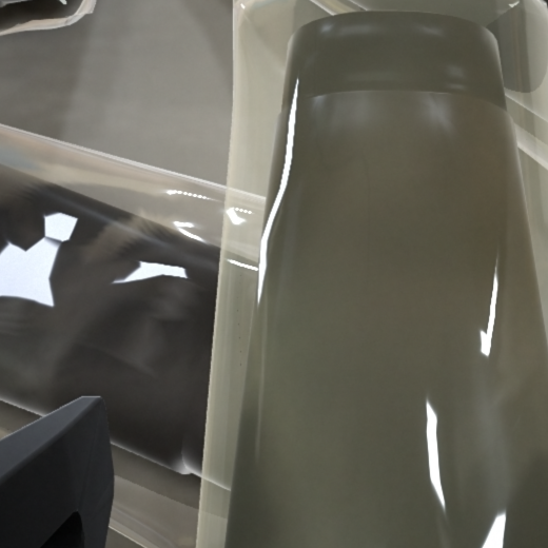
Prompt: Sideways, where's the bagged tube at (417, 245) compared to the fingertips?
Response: right: 7 millimetres

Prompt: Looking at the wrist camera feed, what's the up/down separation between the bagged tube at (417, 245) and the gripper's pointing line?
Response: up: 16 millimetres

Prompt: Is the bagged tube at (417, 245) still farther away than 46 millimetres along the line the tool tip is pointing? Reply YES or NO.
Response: NO

